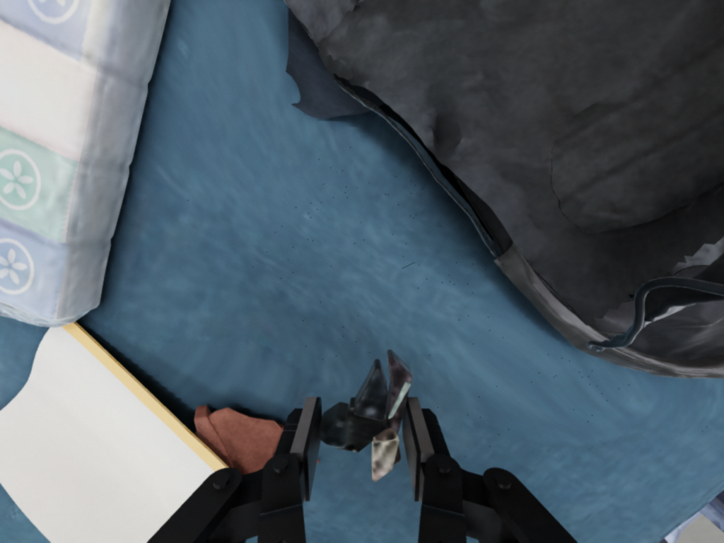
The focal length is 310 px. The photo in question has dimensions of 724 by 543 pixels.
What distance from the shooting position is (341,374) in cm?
24.3

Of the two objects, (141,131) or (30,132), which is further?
(141,131)

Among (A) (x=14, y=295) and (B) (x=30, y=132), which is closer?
(B) (x=30, y=132)

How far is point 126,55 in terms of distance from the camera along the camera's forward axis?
180 mm

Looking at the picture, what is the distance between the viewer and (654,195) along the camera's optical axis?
0.337 ft

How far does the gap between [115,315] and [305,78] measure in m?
0.226

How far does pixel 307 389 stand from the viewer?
0.248 metres

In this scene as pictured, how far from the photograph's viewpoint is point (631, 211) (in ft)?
0.343

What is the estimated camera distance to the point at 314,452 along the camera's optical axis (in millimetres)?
131

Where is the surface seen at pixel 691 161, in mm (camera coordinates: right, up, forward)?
(106, 36, 101)

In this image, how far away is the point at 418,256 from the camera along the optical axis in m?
0.219

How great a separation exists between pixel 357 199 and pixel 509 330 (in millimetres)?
145

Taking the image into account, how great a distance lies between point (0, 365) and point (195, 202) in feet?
0.750

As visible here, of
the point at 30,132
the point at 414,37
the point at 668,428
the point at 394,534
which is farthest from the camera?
the point at 394,534

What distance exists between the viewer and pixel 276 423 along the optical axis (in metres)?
0.245

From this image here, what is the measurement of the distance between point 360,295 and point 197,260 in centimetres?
12.3

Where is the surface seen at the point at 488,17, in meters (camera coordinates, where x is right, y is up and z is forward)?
(0.051, 0.103, 0.126)
